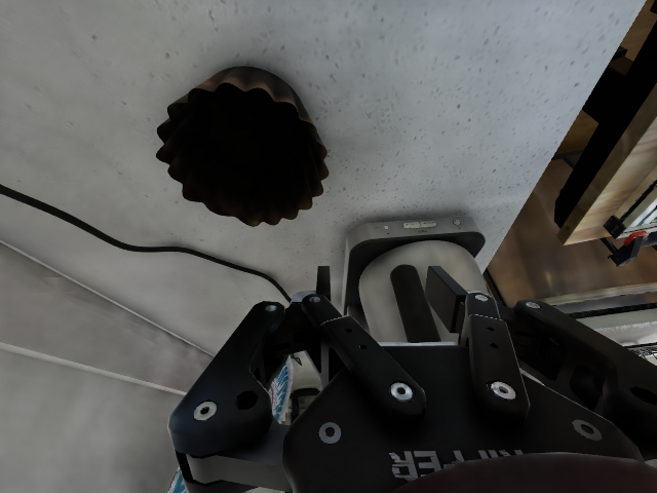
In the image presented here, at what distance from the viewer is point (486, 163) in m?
0.290

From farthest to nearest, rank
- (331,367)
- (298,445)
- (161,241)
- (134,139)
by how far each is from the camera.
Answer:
(161,241) → (134,139) → (331,367) → (298,445)

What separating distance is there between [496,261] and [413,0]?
1074 millimetres

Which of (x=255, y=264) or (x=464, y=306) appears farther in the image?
(x=255, y=264)

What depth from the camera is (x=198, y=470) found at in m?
0.066

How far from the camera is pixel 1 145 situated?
0.230 m

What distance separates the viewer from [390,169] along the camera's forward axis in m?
0.286

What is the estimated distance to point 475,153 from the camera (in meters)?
0.279

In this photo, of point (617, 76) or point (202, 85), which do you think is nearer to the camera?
point (202, 85)

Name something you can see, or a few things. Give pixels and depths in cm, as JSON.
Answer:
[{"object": "dark fluted cup", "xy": [275, 146], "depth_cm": 25.2}, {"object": "power cord", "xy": [79, 224], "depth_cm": 25.0}]

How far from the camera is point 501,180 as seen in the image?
0.311 metres

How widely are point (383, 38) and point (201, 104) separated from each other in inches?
5.78

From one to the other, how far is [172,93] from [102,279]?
334 mm

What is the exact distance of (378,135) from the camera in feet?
0.829

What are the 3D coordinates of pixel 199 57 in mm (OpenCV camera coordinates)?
(-92, -135, 192)

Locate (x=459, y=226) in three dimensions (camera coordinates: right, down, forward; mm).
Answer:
(160, -24, 330)

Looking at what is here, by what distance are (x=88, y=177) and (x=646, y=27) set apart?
175.9cm

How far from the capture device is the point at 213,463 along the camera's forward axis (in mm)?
66
